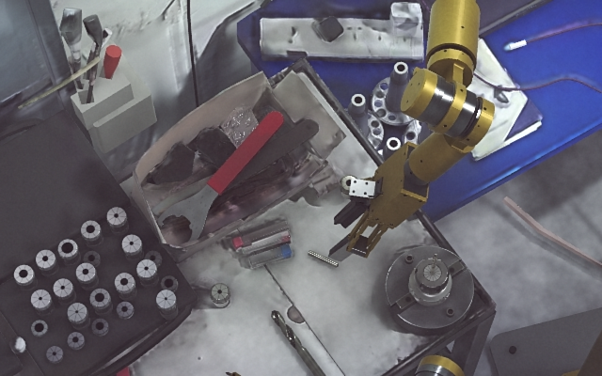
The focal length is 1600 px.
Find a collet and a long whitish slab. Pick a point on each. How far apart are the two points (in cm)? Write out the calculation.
Collet: at (144, 266), depth ≈ 235.1 cm
Long whitish slab: at (384, 39), depth ≈ 291.8 cm
Difference in the image plane ≈ 54.2 cm
Depth difference = 291.8 − 235.1 = 56.7 cm
Straight-line distance = √(difference in the image plane² + depth difference²) = √(54.2² + 56.7²) = 78.4 cm
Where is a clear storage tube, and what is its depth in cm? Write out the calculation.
Position in the image: (287, 251)
Edge pixels: (249, 263), (290, 249)
Span in the image = √((290 − 249)² + (263 − 249)²) = 43 px
Physical span ≈ 6.5 cm
Depth = focal length × physical span ÷ span in the image = 1600 × 6.5 ÷ 43 = 241.9 cm
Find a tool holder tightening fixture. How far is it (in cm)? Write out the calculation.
Position in the image: (439, 319)
Edge pixels: (429, 245), (429, 335)
Span in the image = 335 − 245 = 90 px
Physical span ≈ 13.6 cm
Depth = focal length × physical span ÷ span in the image = 1600 × 13.6 ÷ 90 = 241.8 cm
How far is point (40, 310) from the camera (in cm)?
233.7
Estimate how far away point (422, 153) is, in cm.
209.1
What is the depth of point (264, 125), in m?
2.46
